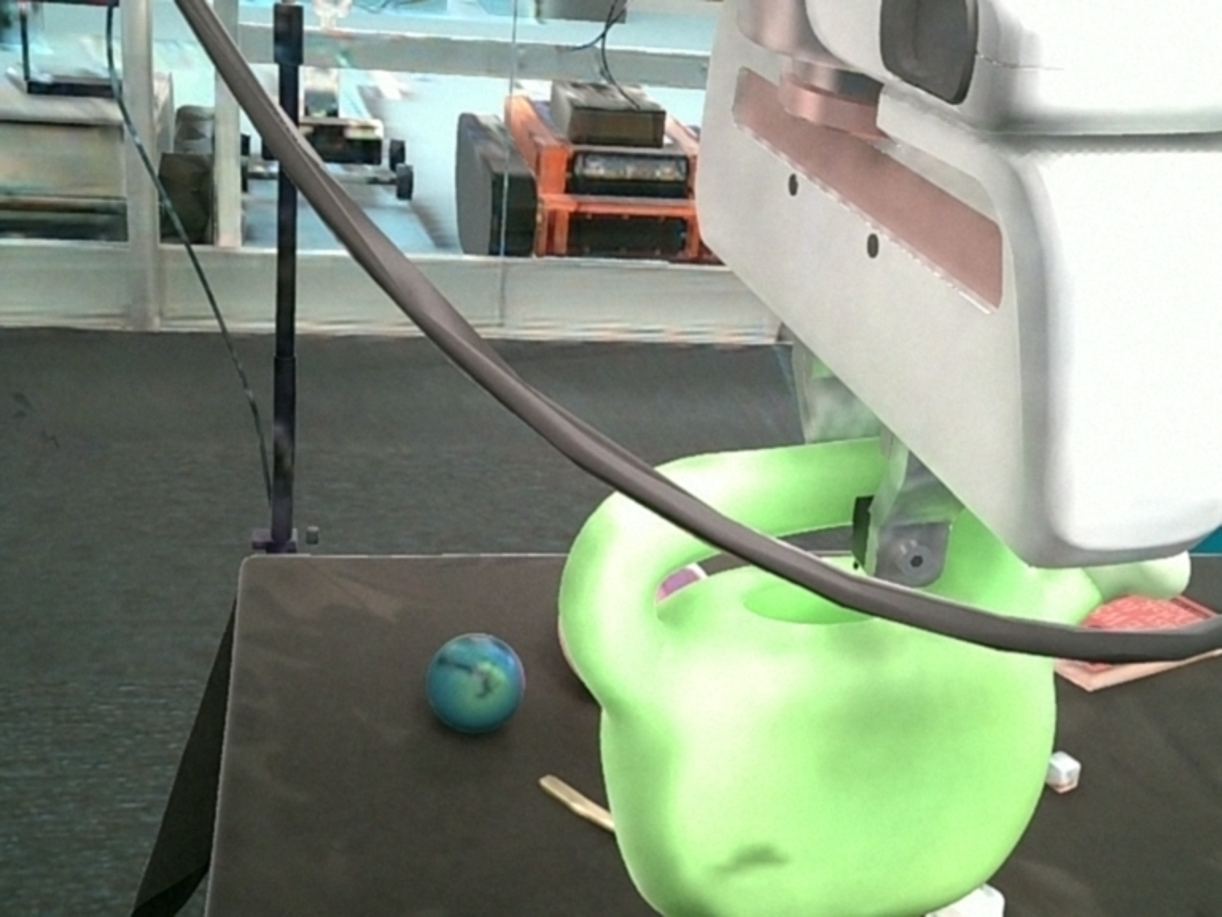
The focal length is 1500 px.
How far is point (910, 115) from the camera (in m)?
0.266
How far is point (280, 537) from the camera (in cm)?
116.6
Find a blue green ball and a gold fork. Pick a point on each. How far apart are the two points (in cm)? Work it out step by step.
Blue green ball: at (473, 702), depth ≈ 93.5 cm
Gold fork: at (549, 780), depth ≈ 92.5 cm
Offset across the image ≈ 6.7 cm
Depth offset = 93.5 - 92.5 = 1.0 cm
Straight-line distance = √(offset across the image² + depth offset²) = √(6.7² + 1.0²) = 6.8 cm
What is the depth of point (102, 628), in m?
2.099
